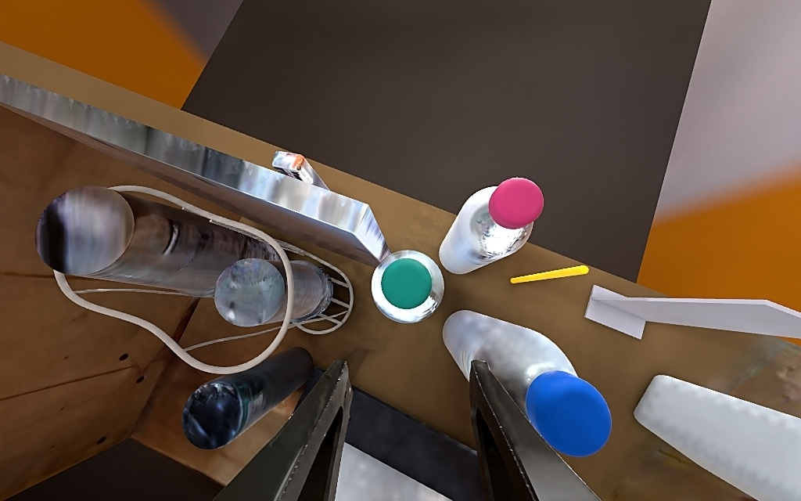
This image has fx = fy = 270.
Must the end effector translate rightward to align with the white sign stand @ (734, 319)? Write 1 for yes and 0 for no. 1
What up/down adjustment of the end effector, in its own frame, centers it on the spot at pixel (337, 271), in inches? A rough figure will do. down 4 inches
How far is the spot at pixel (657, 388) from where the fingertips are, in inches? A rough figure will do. 13 inches
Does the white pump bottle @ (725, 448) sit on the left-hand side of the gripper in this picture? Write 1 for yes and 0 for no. 0
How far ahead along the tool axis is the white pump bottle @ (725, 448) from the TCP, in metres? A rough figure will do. 0.05 metres
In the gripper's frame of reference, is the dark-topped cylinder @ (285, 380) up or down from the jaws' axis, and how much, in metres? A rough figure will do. down 0.14 metres
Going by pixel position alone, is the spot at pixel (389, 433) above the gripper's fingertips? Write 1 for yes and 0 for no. 0
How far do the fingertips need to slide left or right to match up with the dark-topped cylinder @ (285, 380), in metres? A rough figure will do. left 0.11 metres
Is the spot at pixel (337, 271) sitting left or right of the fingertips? left
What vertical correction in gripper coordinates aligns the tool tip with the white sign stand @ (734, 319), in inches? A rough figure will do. down 2 inches
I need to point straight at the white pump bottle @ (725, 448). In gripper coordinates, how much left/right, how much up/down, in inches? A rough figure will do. right 10 inches, then down 6 inches
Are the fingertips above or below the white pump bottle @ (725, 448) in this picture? above
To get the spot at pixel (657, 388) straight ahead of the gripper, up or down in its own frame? down
